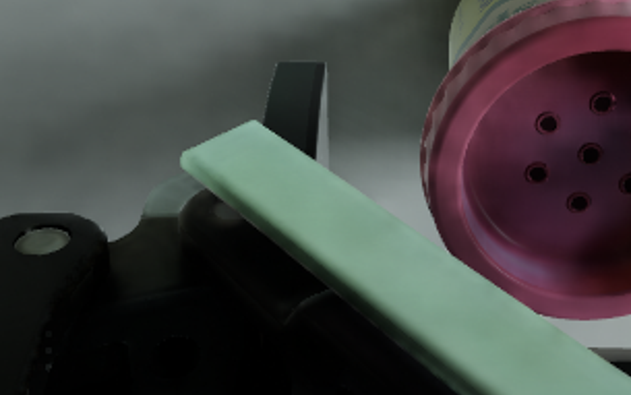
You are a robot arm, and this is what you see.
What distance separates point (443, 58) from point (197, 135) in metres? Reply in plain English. 0.050 m or so.
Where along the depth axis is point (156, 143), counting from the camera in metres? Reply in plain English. Somewhere near 0.221 m.
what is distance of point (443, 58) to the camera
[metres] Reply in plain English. It's roughly 0.209 m from the lens.
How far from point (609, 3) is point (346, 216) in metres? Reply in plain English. Close to 0.070 m.
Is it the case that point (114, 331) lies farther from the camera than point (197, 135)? No
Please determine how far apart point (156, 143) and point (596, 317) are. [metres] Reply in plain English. Best guess: 0.095 m.
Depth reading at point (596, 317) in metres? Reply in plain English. Its depth is about 0.169 m.
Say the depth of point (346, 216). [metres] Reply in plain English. About 0.100 m from the camera.
